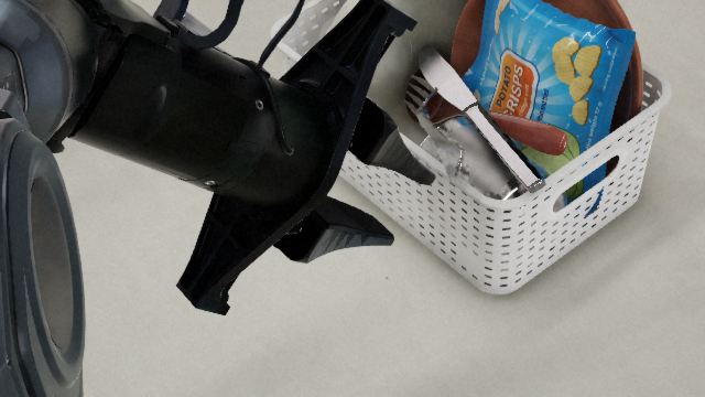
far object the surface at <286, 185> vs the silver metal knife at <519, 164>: the silver metal knife at <519, 164>
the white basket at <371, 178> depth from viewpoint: 87.0cm
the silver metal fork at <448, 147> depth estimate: 77.3cm
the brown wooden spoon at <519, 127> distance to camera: 81.4cm
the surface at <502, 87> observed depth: 85.6cm
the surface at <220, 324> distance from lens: 83.3cm
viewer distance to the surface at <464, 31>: 90.0cm
